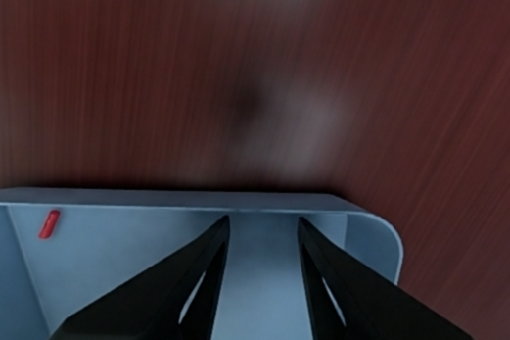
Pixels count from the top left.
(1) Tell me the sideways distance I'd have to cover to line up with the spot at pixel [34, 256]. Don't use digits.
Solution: left by eighteen centimetres
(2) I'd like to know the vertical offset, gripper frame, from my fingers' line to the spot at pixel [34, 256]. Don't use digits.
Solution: down by five centimetres
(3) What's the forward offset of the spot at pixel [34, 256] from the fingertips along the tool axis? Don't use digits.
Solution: one centimetre
